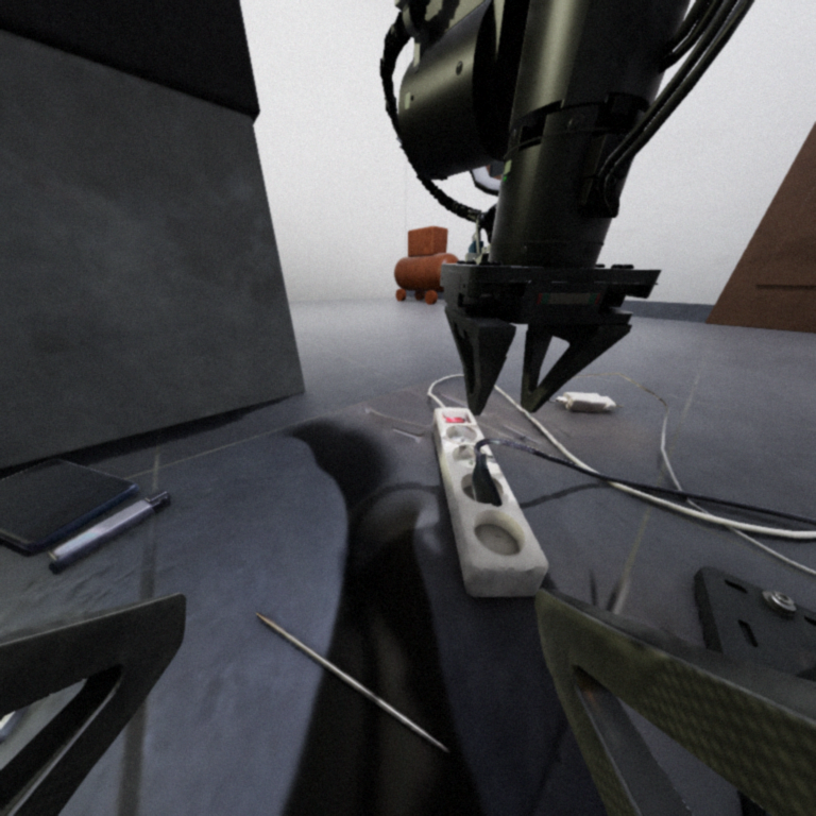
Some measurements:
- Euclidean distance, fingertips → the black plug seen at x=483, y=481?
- 17.2 cm
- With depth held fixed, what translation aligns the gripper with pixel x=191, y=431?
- 31.8 cm left, then 3.7 cm up
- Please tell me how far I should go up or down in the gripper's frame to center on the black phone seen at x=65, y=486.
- 1.6 cm down
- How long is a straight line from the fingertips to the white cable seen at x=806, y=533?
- 41.6 cm
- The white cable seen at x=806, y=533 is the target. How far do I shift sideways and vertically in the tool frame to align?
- 37.9 cm right, then 5.1 cm down
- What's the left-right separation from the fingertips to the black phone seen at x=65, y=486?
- 35.3 cm left
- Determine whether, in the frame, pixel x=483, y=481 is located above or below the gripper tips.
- above
